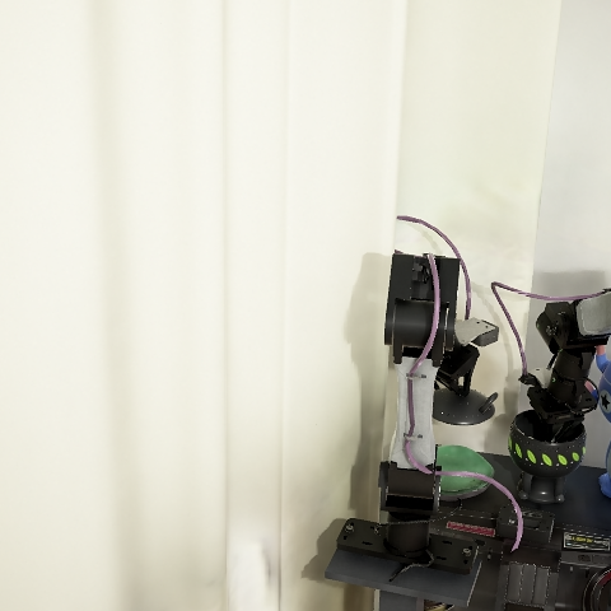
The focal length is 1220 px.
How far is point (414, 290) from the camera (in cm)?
163.2
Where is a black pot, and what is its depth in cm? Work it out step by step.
Pixel: (530, 446)
Edge pixels: (509, 449), (577, 467)
Size in pixels = √((577 − 509)² + (467 − 449)²) = 70 px
True size ≈ 11.7 cm
Depth = focal length × true size ÷ size in pixels = 1220 × 11.7 ÷ 70 = 203.9 cm
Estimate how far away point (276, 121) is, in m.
1.567
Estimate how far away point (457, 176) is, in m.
2.053
